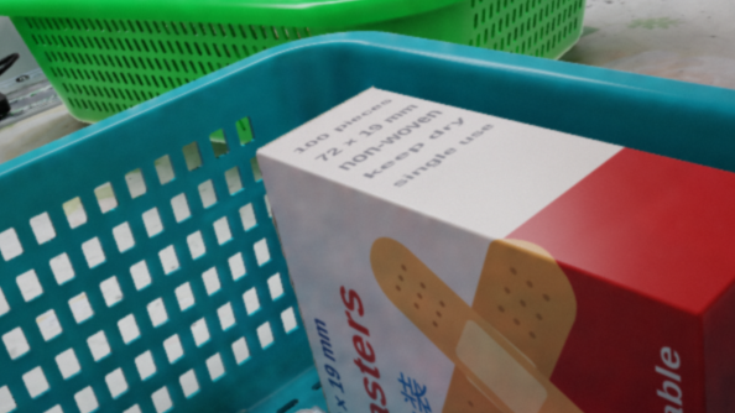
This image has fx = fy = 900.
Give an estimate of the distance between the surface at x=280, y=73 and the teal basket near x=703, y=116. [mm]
148 mm
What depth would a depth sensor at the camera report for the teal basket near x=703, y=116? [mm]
215 mm
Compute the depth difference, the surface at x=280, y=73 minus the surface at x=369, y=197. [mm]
106 mm
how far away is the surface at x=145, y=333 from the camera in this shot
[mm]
287 mm
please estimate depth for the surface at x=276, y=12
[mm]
396 mm
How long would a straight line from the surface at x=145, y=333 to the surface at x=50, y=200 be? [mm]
52 mm
